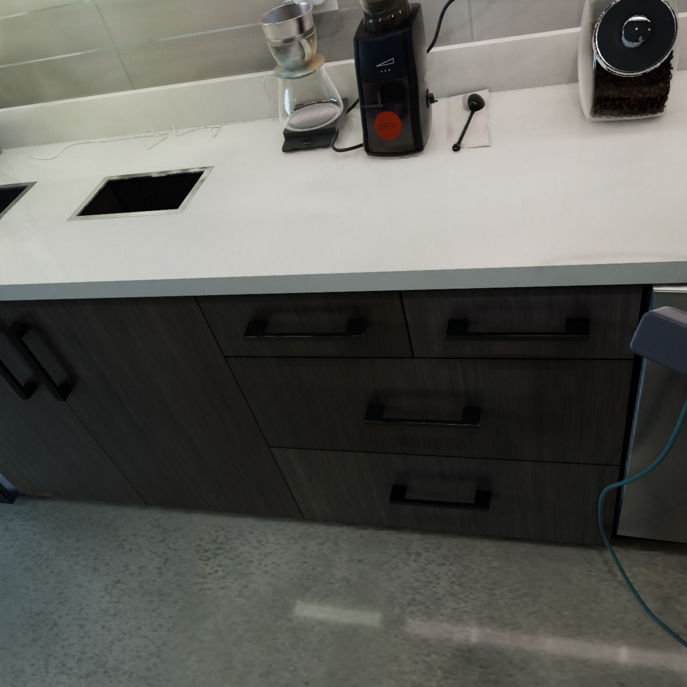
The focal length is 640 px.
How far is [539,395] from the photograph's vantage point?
1.15 metres

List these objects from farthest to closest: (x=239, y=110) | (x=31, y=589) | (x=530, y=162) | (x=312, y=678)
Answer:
1. (x=31, y=589)
2. (x=239, y=110)
3. (x=312, y=678)
4. (x=530, y=162)

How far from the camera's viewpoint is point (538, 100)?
1294 millimetres

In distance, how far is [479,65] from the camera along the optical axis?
4.354 ft

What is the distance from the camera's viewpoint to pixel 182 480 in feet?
5.47

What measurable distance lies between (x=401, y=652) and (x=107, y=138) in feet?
4.70

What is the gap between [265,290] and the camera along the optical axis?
1.09 m

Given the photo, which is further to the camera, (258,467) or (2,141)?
(2,141)

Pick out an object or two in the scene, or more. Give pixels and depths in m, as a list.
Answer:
- cabinet door [128, 379]: 1.392 m
- coffee dripper [283, 40]: 1.239 m
- white napkin [470, 139]: 1.235 m
- jar lid [641, 36]: 1.025 m
- black coffee grinder [382, 79]: 1.156 m
- drawer [462, 488]: 1.411 m

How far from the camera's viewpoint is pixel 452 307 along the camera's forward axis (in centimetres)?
104.2

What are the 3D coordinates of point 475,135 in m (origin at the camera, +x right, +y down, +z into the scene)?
(0.255, -0.401, 1.243)

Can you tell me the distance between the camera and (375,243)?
1.06 meters

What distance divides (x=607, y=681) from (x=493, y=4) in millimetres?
1364

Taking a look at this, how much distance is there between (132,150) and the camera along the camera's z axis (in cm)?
156.3

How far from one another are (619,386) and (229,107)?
3.476 feet

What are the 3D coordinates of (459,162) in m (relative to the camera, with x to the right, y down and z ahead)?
(0.214, -0.334, 1.188)

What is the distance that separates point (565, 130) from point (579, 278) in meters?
0.40

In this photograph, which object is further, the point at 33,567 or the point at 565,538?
the point at 33,567
